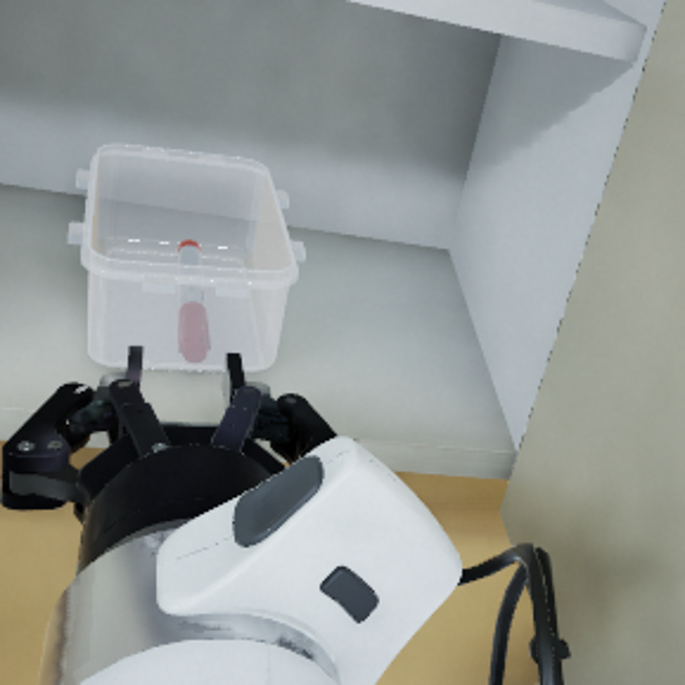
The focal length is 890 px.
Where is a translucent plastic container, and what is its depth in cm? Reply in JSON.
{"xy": [119, 178], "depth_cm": 62.8}
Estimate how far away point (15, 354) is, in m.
0.520
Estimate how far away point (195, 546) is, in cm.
25.5
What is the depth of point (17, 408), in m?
0.480
